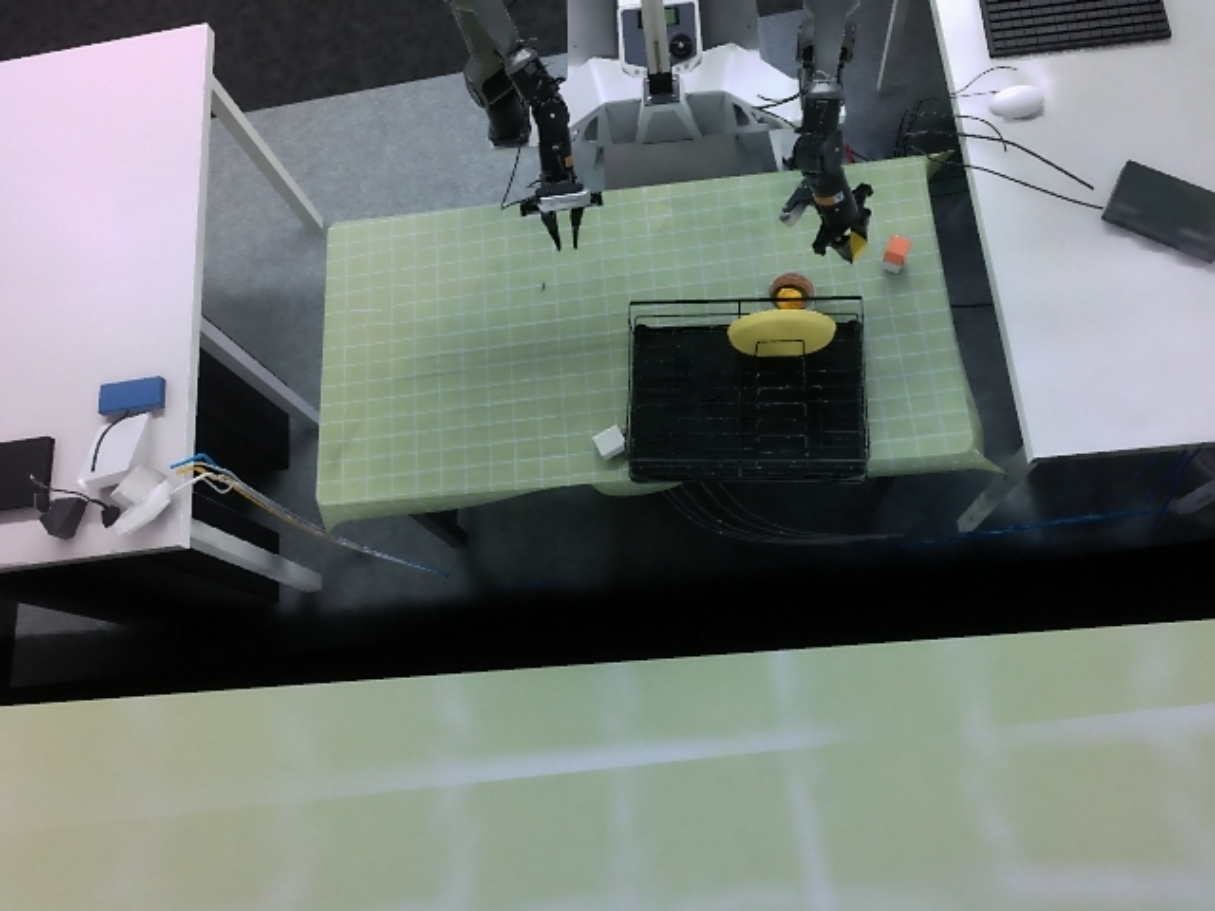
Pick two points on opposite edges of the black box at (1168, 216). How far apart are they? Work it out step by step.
True size ≈ 11.6 cm
Edge pixels: (1158, 242), (1183, 180)
Apparent size = √((1183 - 1158)² + (242 - 180)²) = 67 px
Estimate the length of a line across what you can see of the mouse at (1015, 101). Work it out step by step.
True size ≈ 9.6 cm
Edge pixels: (989, 101), (1044, 101)
Apparent size = 1044 - 989 = 55 px
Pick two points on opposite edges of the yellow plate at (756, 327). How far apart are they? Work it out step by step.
True size ≈ 17.6 cm
Edge pixels: (727, 333), (832, 333)
Apparent size = 832 - 727 = 105 px
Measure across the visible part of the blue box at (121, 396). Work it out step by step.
True size ≈ 13.2 cm
Edge pixels: (98, 400), (164, 391)
Apparent size = √((164 - 98)² + (400 - 391)²) = 67 px
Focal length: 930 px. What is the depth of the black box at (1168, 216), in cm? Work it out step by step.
Depth = focal length · true size / apparent size = 930 · 11.6 / 67 = 161.0 cm
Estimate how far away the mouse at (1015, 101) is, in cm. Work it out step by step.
Depth = focal length · true size / apparent size = 930 · 9.6 / 55 = 162.3 cm
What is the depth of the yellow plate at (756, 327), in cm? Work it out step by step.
Depth = focal length · true size / apparent size = 930 · 17.6 / 105 = 155.9 cm
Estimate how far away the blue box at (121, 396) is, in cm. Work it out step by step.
Depth = focal length · true size / apparent size = 930 · 13.2 / 67 = 183.2 cm
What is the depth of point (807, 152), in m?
1.432
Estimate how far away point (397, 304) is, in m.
1.843
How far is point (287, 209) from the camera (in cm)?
277.3
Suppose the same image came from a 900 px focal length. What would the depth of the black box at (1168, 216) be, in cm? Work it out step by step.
Depth = focal length · true size / apparent size = 900 · 11.6 / 67 = 155.8 cm
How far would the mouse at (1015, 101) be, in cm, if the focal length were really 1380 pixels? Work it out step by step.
Depth = focal length · true size / apparent size = 1380 · 9.6 / 55 = 240.9 cm
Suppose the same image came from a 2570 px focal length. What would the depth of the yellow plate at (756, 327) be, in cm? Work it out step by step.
Depth = focal length · true size / apparent size = 2570 · 17.6 / 105 = 430.8 cm
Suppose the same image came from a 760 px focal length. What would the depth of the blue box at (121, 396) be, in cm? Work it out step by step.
Depth = focal length · true size / apparent size = 760 · 13.2 / 67 = 149.7 cm
